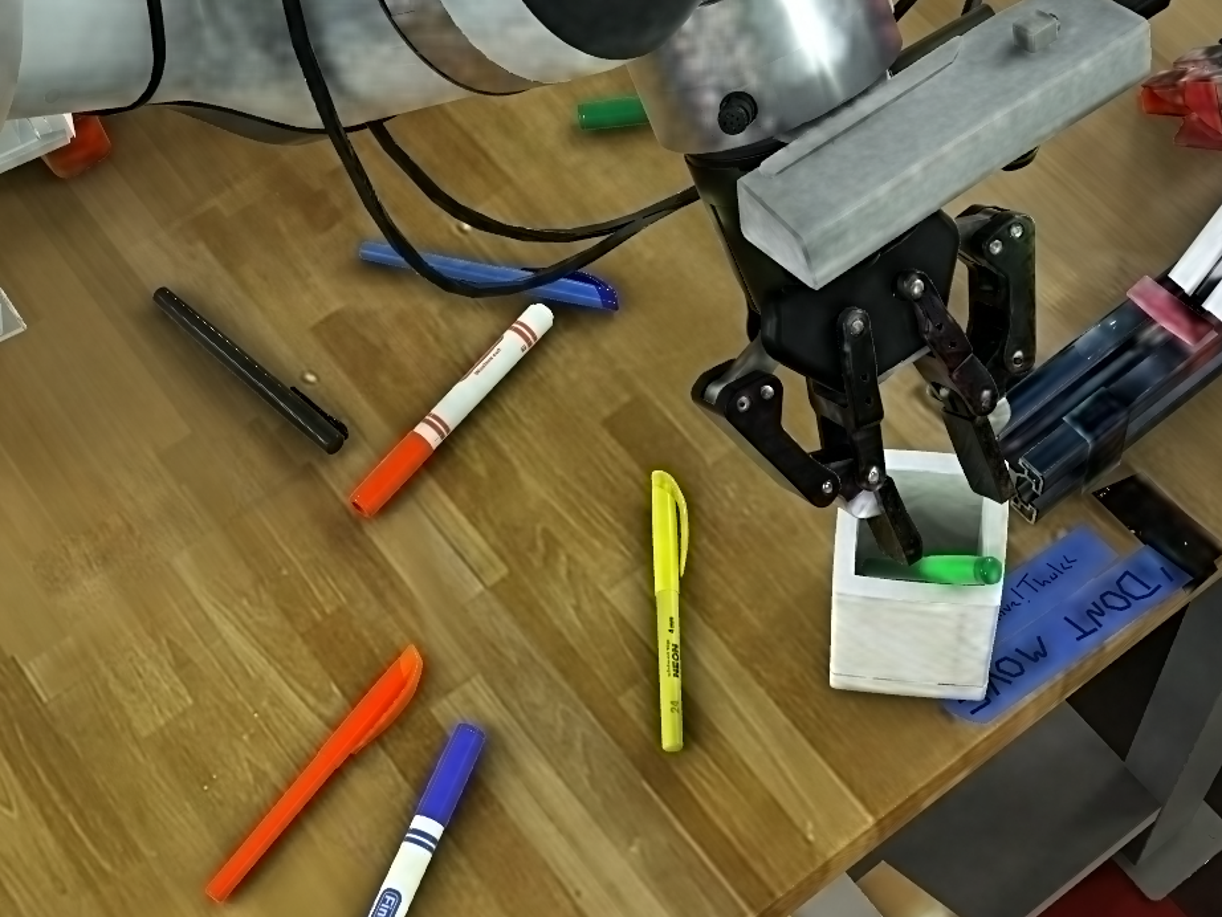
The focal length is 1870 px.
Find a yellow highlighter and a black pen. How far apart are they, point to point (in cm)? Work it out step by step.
Yellow highlighter: pixel (667, 651), depth ≈ 82.7 cm
Black pen: pixel (232, 351), depth ≈ 91.7 cm
Difference in the image plane ≈ 25.6 cm
Depth difference = 91.7 - 82.7 = 9.0 cm
Distance = √(difference in the image plane² + depth difference²) = √(25.6² + 9.0²) = 27.1 cm
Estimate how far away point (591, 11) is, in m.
0.484
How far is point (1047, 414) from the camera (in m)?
0.850
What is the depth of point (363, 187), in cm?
56.1
